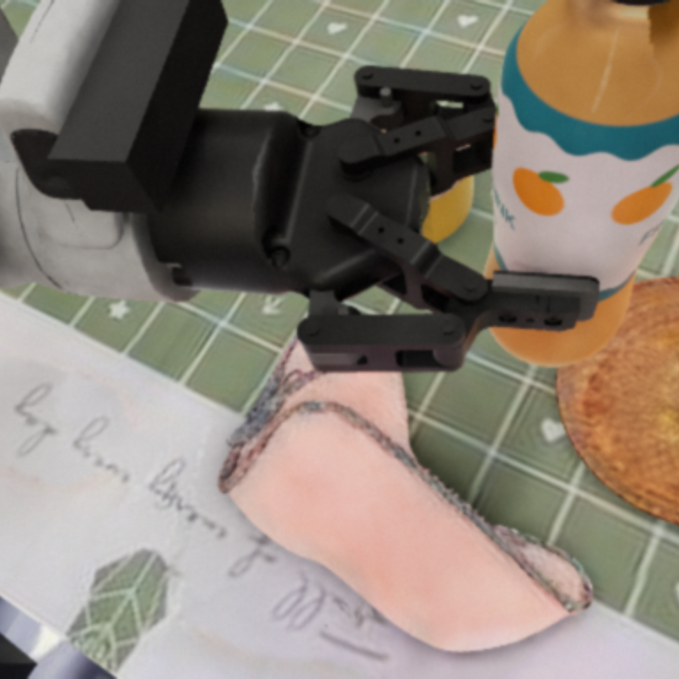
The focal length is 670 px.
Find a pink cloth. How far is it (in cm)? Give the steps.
Pixel: (393, 517)
Endpoints: (257, 401), (567, 616)
Size in the image = sqrt((567 - 257)^2 + (616 - 401)^2) = 377 px
Actual size: about 20.6 cm
Depth = focal length * actual size / size in the image = 670 * 20.6 / 377 = 36.6 cm
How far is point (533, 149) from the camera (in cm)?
19.2
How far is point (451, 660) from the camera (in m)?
0.340
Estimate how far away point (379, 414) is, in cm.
39.6
